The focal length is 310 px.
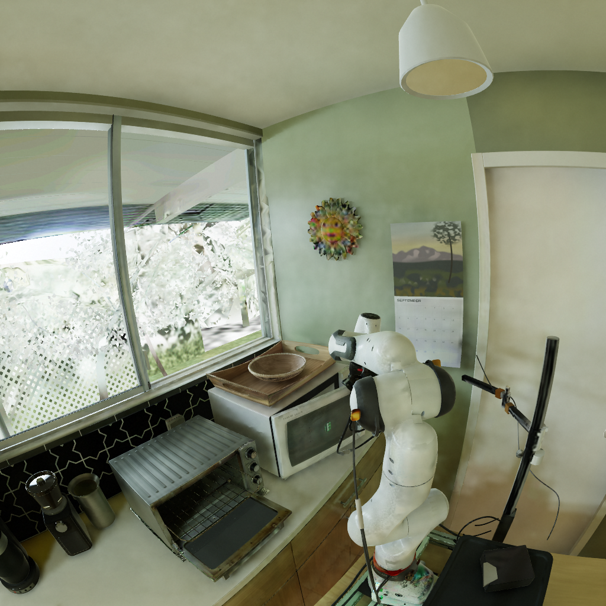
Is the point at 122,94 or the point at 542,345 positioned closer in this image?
the point at 122,94

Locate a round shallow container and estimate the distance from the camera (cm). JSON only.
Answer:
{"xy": [280, 368], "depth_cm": 137.3}

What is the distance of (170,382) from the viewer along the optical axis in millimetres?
1239

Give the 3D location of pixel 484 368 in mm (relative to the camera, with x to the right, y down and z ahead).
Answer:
(757, 274, 1128)

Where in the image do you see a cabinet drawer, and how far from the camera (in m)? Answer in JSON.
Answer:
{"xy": [271, 574], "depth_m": 0.728}

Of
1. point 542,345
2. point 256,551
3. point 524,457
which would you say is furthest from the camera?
point 542,345

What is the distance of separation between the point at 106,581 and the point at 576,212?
2004mm

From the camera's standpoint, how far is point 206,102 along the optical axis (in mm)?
1107

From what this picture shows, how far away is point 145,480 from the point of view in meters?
0.73

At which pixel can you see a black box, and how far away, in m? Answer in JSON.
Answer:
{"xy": [498, 577], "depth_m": 0.434}

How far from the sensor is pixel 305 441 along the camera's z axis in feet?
3.53

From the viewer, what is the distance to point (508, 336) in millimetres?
1071

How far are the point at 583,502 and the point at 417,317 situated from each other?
4.519 feet

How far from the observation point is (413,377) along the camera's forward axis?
0.56 m

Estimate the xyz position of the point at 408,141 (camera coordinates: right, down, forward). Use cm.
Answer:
(43.5, -67.1, 112.5)

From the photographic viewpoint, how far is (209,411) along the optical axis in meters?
1.35

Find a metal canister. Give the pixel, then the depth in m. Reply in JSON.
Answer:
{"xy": [92, 508], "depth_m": 0.725}

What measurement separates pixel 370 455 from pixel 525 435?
0.74 metres

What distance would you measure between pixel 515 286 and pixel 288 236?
1102 millimetres

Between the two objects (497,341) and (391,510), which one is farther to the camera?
(497,341)

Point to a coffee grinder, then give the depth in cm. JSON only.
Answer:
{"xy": [73, 543], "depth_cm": 59.3}

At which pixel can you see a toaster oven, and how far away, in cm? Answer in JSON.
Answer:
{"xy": [168, 487], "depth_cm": 71.7}

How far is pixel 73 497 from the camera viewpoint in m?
0.78
